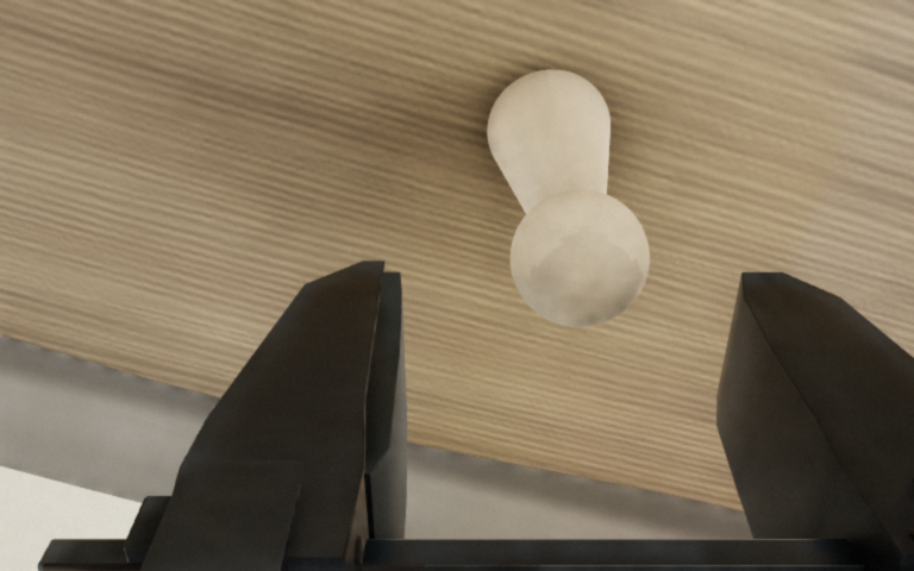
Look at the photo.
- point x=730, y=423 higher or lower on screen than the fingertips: lower
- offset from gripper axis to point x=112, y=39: 3.1 inches to the left; 0.9 inches up
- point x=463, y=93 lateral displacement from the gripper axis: 0.5 inches to the left
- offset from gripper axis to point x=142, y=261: 3.3 inches to the left; 1.0 inches down
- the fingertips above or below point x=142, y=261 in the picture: below
